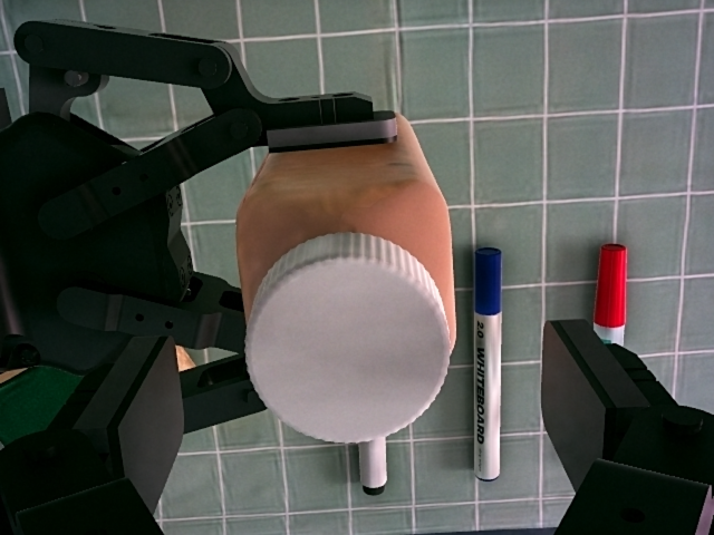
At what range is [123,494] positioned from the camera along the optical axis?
89 mm

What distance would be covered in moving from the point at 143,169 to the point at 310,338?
0.323ft

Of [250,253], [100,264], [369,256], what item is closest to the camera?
[369,256]

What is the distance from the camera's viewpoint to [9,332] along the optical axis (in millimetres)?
248

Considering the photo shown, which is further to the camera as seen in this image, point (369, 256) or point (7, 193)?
point (7, 193)

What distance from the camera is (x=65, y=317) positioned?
241 millimetres

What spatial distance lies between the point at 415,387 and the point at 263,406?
0.358 feet

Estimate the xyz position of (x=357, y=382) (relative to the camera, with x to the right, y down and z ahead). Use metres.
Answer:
(0.000, 0.023, 0.160)

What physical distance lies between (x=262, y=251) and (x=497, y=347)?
29.8 cm

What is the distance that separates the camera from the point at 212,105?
234mm

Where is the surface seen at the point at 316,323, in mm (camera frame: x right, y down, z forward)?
(-8, 11, 156)

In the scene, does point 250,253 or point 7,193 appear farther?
point 7,193

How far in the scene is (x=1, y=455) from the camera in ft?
0.352

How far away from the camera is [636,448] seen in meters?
0.103

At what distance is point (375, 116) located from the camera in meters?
0.241

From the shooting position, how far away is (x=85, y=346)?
25.3 cm

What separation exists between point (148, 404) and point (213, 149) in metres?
0.116

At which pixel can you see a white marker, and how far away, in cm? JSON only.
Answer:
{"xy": [486, 437], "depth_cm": 47.1}
